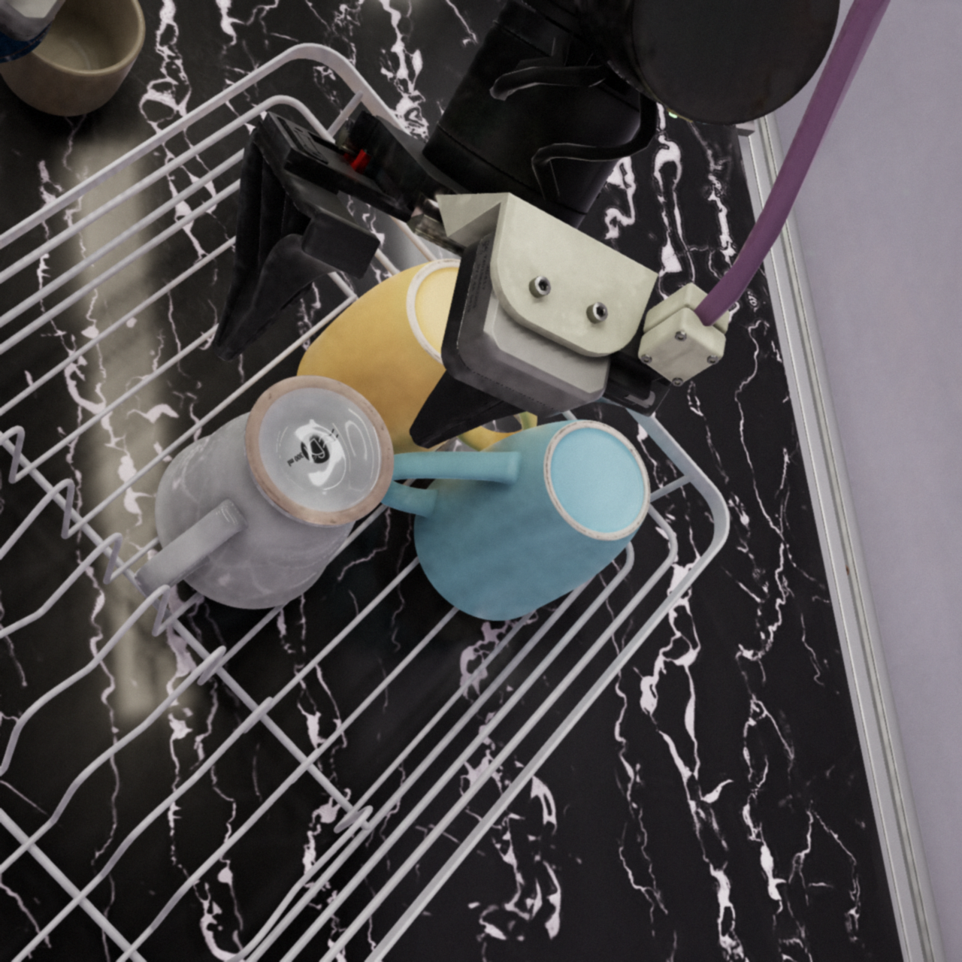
Edge to edge, how wide is the light blue mug at column 579, row 503, in centimetres? Number only.
8.6
